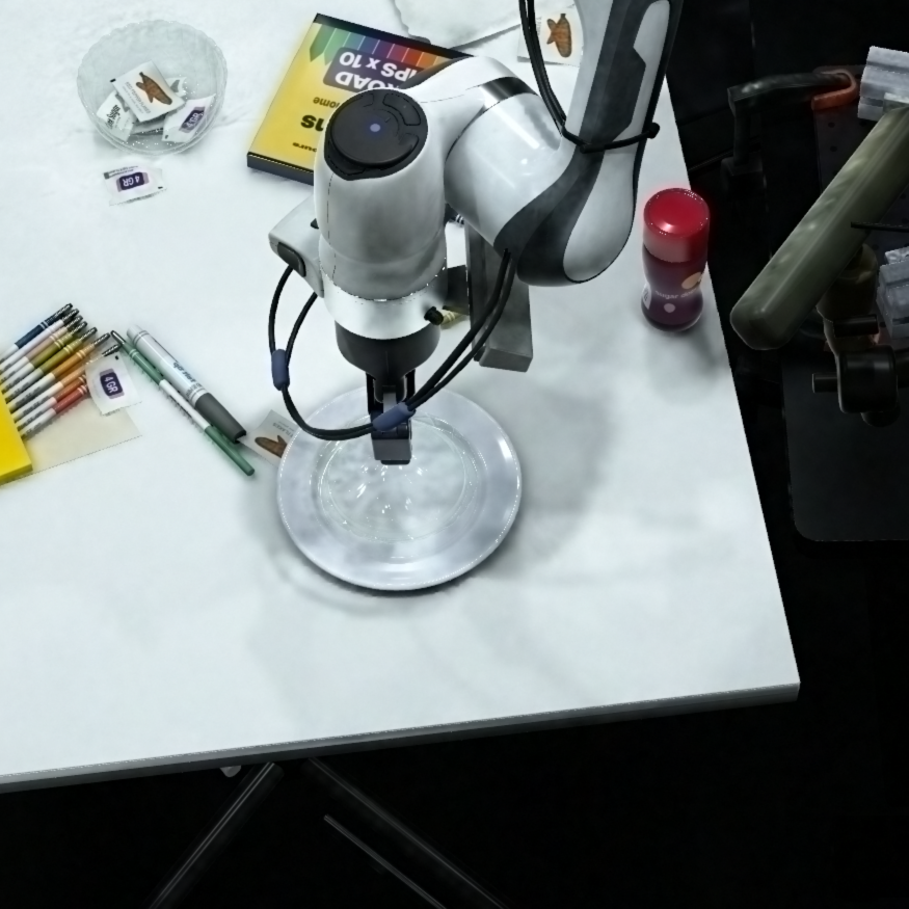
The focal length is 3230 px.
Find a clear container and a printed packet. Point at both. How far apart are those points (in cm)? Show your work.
Clear container: at (166, 39), depth ≈ 268.2 cm
Printed packet: at (111, 386), depth ≈ 251.9 cm
Gap in the image plane ≈ 28.9 cm
Depth gap = 268.2 − 251.9 = 16.3 cm
Distance = √(gap in the image plane² + depth gap²) = √(28.9² + 16.3²) = 33.2 cm
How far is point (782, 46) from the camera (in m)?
2.691
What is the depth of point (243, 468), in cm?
246.7
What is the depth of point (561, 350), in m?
2.527
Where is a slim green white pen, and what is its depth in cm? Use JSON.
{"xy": [204, 424], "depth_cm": 249.1}
